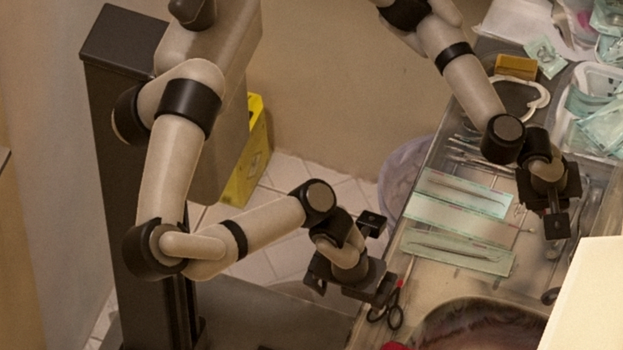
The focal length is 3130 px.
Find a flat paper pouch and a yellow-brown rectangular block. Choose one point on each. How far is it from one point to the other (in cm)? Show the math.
Flat paper pouch: pixel (467, 228), depth ≈ 509.3 cm
Yellow-brown rectangular block: pixel (528, 65), depth ≈ 522.3 cm
Gap across the image ≈ 29.8 cm
Depth gap = 522.3 - 509.3 = 13.0 cm
Distance = √(gap across the image² + depth gap²) = √(29.8² + 13.0²) = 32.5 cm
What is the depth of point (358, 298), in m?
4.87
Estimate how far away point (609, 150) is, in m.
5.09
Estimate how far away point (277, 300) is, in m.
5.88
